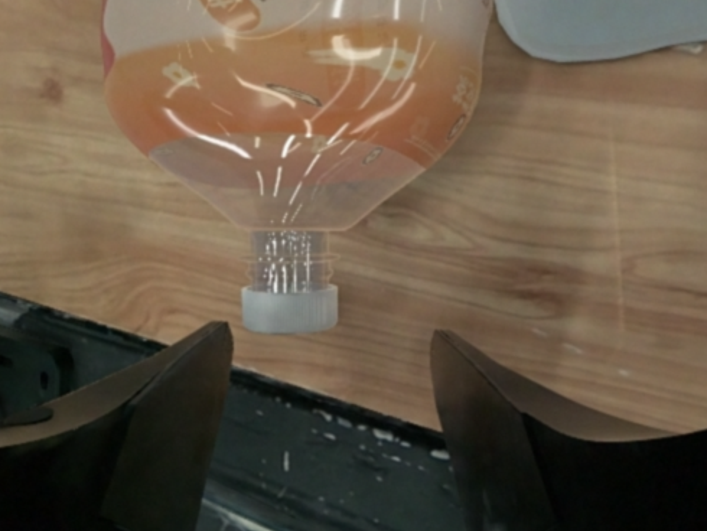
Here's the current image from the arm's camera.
<question>How far is the point at [97, 354] beyond the point at [367, 390] as seen from the camera?
A: 2.4 in B: 0.6 in C: 1.0 in D: 1.5 in</question>
<answer>A: 2.4 in</answer>
<question>Which is the more distant of the point at [61, 108] and the point at [525, 214]?
A: the point at [61, 108] B: the point at [525, 214]</question>
<answer>A: the point at [61, 108]</answer>
<question>Less than 13 in between the lens and the point at [650, 302]?
A: Yes B: No</question>
<answer>A: Yes</answer>
<question>Range to the point at [55, 319]?
A: 10.0 in B: 34.9 in C: 18.7 in D: 5.3 in</question>
<answer>A: 10.0 in</answer>
<question>What is the true 3D distance from the point at [525, 214] to the point at [650, 302]?
A: 1.8 in B: 5.4 in C: 2.6 in D: 3.8 in</question>
<answer>A: 1.8 in</answer>
